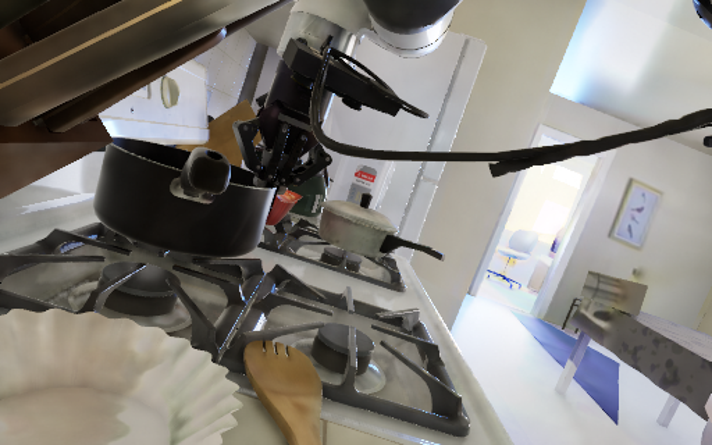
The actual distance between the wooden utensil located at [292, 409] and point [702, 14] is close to 0.640 m.
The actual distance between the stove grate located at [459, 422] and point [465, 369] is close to 0.149 m.
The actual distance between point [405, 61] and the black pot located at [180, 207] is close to 1.507 m.
